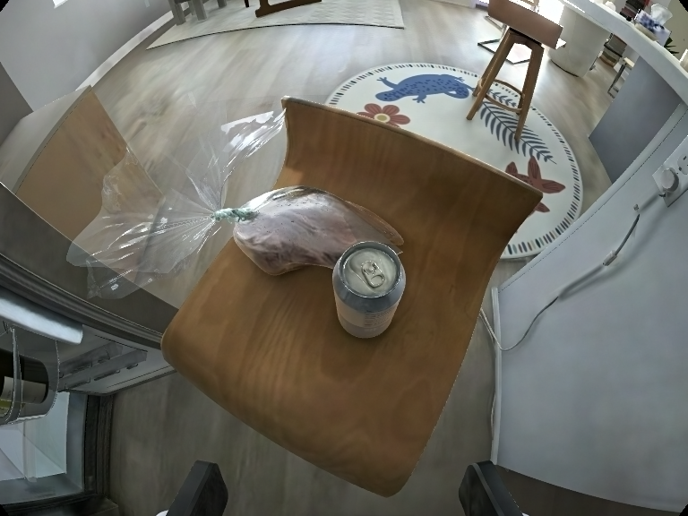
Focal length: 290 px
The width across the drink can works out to 6 cm.
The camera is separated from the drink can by 24 cm.
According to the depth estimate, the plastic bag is 30 cm from the camera.
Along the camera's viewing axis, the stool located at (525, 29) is 80 cm out.
